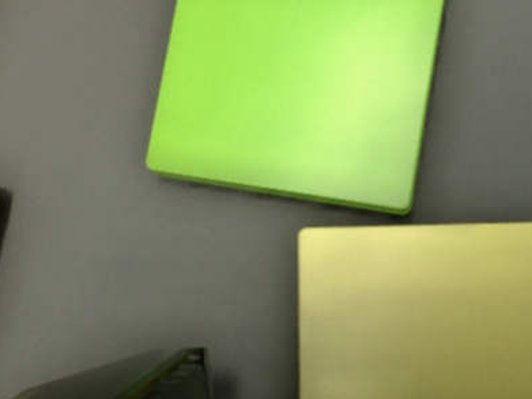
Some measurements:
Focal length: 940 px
For the next grasp on the point at 231,279, shift left or shift right? -> left
For the next grasp on the point at 17,309, shift left or shift right? -> left
By how much should the gripper move forward to bring its tips level with the point at 231,279 in inches? -> about 0.5 inches
How far ahead of the fingertips is the point at 17,309, measured along the gripper's pointing direction in inches? -> about 0.5 inches
Along the gripper frame's vertical axis, how far is the point at 231,279 from where the gripper points in inches? -> 0.1 inches up
